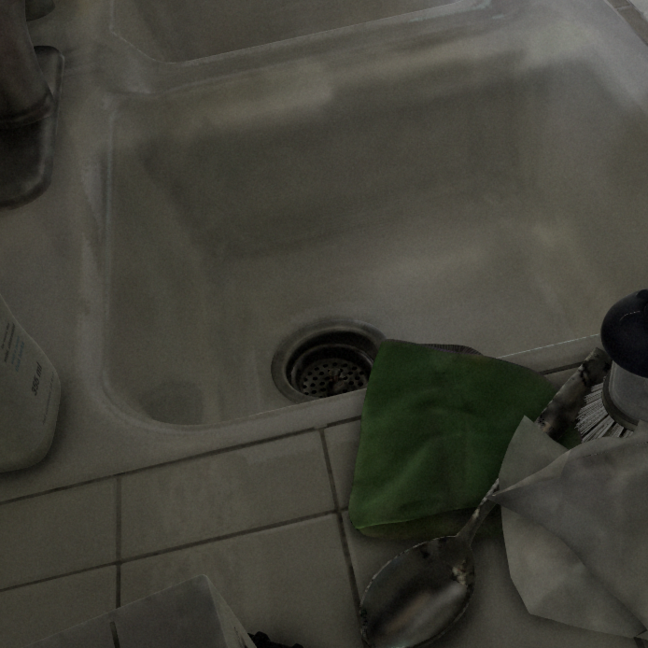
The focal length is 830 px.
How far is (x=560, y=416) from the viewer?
41.1cm

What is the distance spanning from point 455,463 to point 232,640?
264 millimetres

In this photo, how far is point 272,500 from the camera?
416 millimetres

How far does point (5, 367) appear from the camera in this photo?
1.429 feet

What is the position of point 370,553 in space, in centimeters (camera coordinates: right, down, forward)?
(2.2, 10.9, 38.3)

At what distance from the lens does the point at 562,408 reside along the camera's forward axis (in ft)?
1.36

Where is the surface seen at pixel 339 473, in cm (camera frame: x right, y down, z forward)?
(0.8, 7.8, 42.1)

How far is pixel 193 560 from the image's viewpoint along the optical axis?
39.7 cm

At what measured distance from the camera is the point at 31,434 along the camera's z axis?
0.45m

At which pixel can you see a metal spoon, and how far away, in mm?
[407,584], 358 mm

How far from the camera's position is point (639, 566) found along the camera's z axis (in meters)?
0.32

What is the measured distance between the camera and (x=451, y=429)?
16.53 inches
